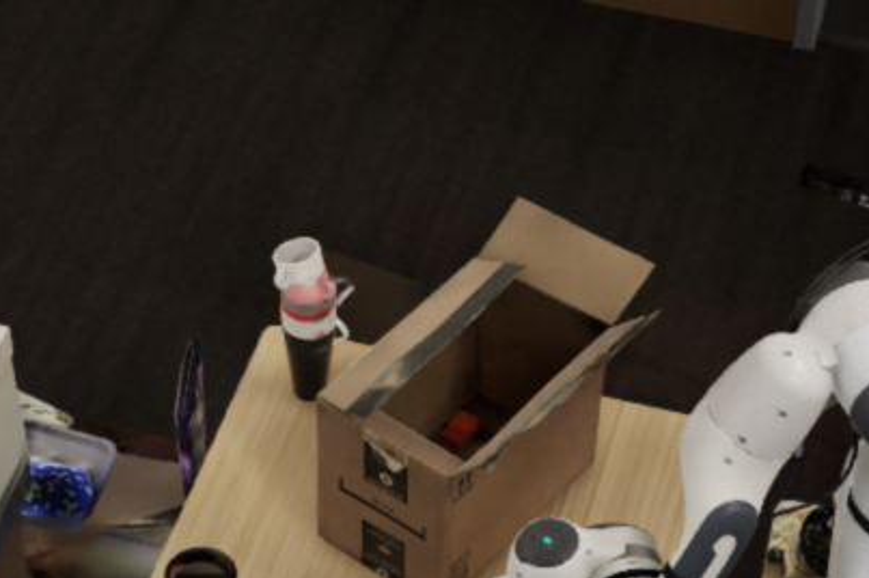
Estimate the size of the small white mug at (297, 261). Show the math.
Real span ≈ 6.0 cm
Opposite edges: (276, 266), (320, 256)
Apparent span = √((320 − 276)² + (266 − 256)²) = 45 px
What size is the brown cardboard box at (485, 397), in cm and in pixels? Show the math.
Real span ≈ 53.7 cm
Opposite edges: (336, 547), (631, 252)
Apparent span = √((631 − 336)² + (547 − 252)²) = 417 px
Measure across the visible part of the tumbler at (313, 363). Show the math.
Real span ≈ 5.8 cm
Opposite edges: (289, 364), (331, 363)
Apparent span = √((331 − 289)² + (364 − 363)²) = 42 px
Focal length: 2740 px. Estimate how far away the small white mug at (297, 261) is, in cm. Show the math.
Distance = focal length × real span ÷ apparent span = 2740 × 6.0 ÷ 45 = 365.3 cm
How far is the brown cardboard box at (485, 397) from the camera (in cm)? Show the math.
Distance = focal length × real span ÷ apparent span = 2740 × 53.7 ÷ 417 = 352.8 cm
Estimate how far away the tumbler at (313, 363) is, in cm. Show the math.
Distance = focal length × real span ÷ apparent span = 2740 × 5.8 ÷ 42 = 378.4 cm
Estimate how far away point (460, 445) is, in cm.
367.0
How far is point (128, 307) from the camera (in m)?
5.017
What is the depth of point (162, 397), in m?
4.859
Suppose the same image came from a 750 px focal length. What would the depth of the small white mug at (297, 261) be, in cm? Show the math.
Distance = focal length × real span ÷ apparent span = 750 × 6.0 ÷ 45 = 100.0 cm
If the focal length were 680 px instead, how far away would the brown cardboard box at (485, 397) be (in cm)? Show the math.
Distance = focal length × real span ÷ apparent span = 680 × 53.7 ÷ 417 = 87.6 cm
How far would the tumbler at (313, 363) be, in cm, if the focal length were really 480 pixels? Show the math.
Distance = focal length × real span ÷ apparent span = 480 × 5.8 ÷ 42 = 66.3 cm
